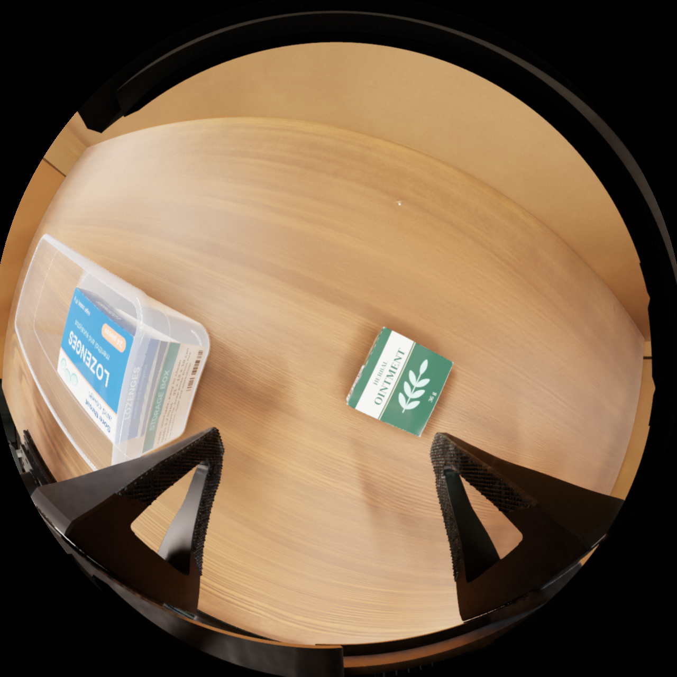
Question: Along the viewing direction, how far away is the green ointment box @ (400, 394)?
a: 338 millimetres
b: 83 millimetres
c: 168 millimetres
d: 682 millimetres
Answer: c

Question: I'd like the distance from the camera to the point at (391, 603).
a: 242 millimetres
b: 157 millimetres
Answer: b

Question: Report the depth value at the point at (148, 243).
a: 371 millimetres
b: 206 millimetres
Answer: b

Question: Tell me how far into the scene the point at (524, 342) sits, measured from the camera.
a: 97 millimetres
b: 196 millimetres
Answer: b

Question: Can you estimate how far the green ointment box @ (400, 394) is from the point at (155, 514)?
a: 202 millimetres
b: 313 millimetres
Answer: b

